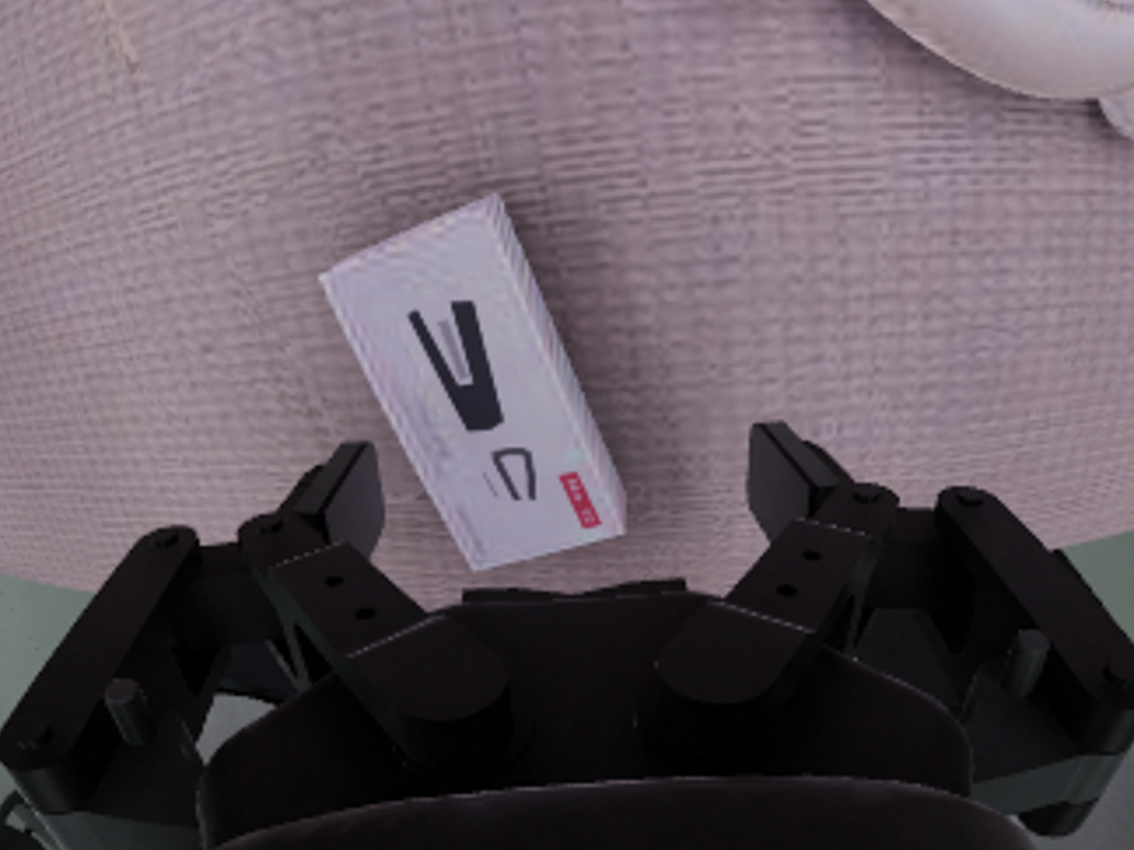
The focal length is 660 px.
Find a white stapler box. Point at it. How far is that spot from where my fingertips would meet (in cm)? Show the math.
Where the fingertips would meet: pixel (563, 462), depth ≈ 15.4 cm
White stapler box: pixel (516, 491), depth ≈ 23.2 cm
Ahead = object depth - fingertip depth = 23.2 - 15.4 = 7.8 cm
Right of the fingertips ≈ -1.6 cm
Down from the fingertips ≈ 2.3 cm
Straight-line distance = sqrt(ahead^2 + right^2 + down^2) = sqrt(7.8^2 + (-1.6)^2 + 2.3^2) = 8.3 cm
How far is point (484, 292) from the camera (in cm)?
20.6
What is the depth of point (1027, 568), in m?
0.076
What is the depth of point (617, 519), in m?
0.233
